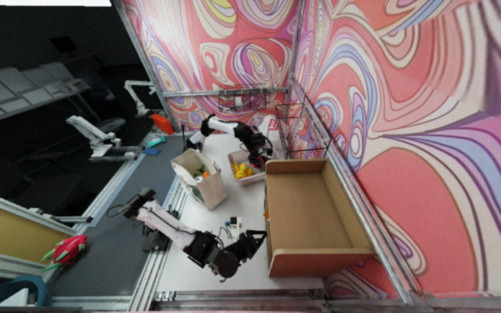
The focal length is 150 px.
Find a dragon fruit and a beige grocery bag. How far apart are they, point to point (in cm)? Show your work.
Dragon fruit: pixel (72, 243), depth ≈ 69.6 cm
Beige grocery bag: pixel (209, 189), depth ≈ 74.9 cm
Difference across the image ≈ 66.5 cm
Depth difference = 74.9 - 69.6 = 5.3 cm
Total distance = √(difference across the image² + depth difference²) = √(66.5² + 5.3²) = 66.7 cm
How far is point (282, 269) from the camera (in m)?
0.52
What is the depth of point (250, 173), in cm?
100.1
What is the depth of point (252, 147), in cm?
86.2
